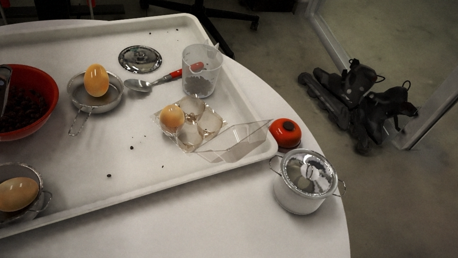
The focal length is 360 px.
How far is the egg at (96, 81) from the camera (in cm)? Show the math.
True size ≈ 6.2 cm
Edge pixels: (96, 63), (96, 96)
Size in the image = 96 − 63 = 33 px
Distance from the camera = focal length × true size / size in the image = 360 × 6.2 / 33 = 67.6 cm
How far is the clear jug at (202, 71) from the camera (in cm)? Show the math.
True size ≈ 10.8 cm
Edge pixels: (202, 43), (203, 97)
Size in the image = √((203 − 202)² + (97 − 43)²) = 54 px
Distance from the camera = focal length × true size / size in the image = 360 × 10.8 / 54 = 72.0 cm
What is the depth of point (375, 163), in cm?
170.5
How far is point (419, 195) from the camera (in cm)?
163.0
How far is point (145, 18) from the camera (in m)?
0.846
